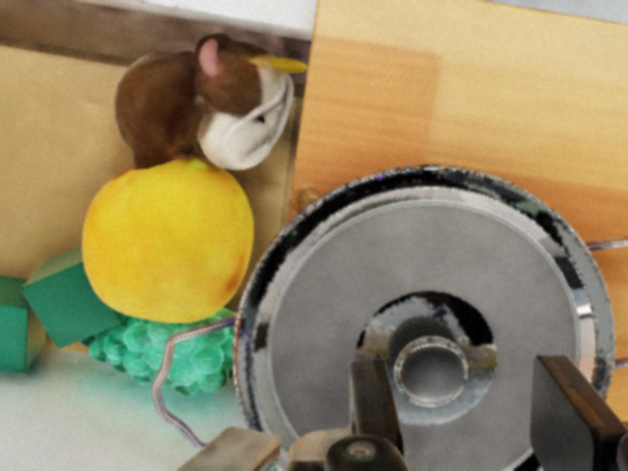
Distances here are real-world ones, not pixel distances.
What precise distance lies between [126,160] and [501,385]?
0.601 feet

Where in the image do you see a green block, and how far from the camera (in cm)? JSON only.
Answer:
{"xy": [12, 340], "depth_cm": 30.9}

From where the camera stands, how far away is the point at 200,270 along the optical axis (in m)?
0.262

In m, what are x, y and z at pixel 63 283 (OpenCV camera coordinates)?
(-0.097, 0.018, 0.301)

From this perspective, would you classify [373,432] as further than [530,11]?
No

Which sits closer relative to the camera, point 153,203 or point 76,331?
point 153,203

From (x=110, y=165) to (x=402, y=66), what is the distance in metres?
0.149

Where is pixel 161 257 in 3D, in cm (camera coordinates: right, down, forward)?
(-5.0, 0.7, 25.6)

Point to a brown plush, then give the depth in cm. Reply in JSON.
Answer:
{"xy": [199, 107], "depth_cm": 26.3}

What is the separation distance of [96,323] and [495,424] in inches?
6.74

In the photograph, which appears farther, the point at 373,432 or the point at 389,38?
the point at 389,38

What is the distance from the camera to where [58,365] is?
328mm

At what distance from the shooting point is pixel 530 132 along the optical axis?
21.6 cm

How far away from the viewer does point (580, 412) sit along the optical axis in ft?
0.441

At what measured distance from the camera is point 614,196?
0.220m

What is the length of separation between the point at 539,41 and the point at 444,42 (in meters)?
0.027

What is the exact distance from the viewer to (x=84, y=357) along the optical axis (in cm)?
34.0

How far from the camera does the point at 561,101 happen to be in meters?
0.214

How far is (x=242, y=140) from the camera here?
25.3 cm

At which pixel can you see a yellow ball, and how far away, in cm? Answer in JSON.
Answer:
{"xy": [189, 240], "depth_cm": 25.8}
